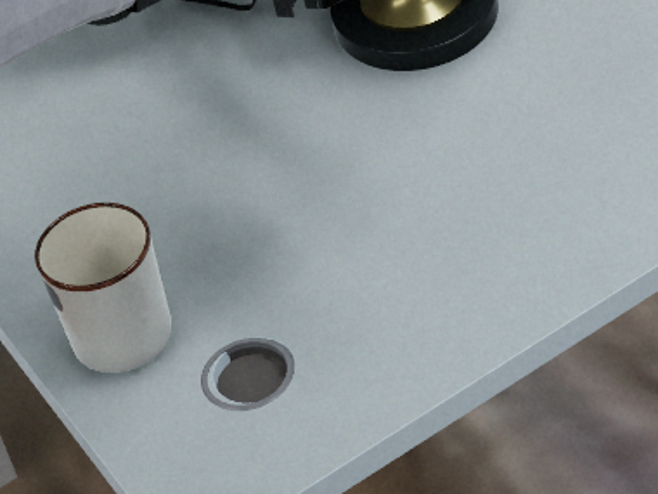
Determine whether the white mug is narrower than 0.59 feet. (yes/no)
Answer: yes
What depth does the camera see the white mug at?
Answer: 5 feet
